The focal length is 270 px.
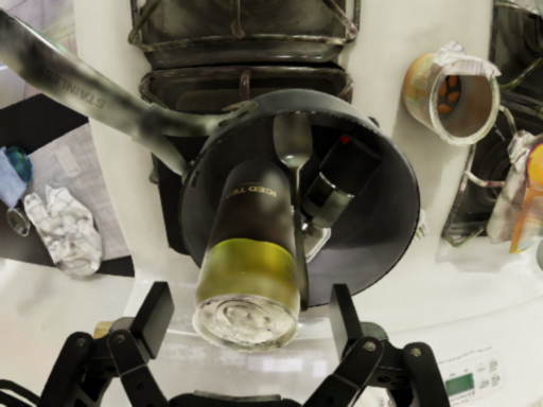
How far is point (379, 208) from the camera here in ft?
0.772

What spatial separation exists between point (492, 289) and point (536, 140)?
0.259 m

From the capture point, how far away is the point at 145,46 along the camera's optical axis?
222mm

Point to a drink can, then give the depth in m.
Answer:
[249, 214], 0.161 m

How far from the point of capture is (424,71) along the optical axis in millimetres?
205

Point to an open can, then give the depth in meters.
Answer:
(427, 68), 0.201 meters

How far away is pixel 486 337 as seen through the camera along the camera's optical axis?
0.800 feet

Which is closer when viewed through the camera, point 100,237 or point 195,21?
point 195,21

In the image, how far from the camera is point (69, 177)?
1.580 feet

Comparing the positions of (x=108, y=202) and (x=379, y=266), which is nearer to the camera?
(x=379, y=266)

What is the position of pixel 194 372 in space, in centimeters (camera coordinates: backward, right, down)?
(-24.0, -8.0, 17.5)

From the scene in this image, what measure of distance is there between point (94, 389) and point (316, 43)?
31.5cm

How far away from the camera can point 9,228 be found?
58.1 cm

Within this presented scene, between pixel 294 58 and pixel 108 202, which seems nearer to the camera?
pixel 294 58

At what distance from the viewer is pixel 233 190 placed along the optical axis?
0.192 m

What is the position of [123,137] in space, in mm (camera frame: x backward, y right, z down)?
(-278, -170, -76)

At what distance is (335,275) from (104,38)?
33.2cm

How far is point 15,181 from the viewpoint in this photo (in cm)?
46.6

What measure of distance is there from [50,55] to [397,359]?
207 millimetres
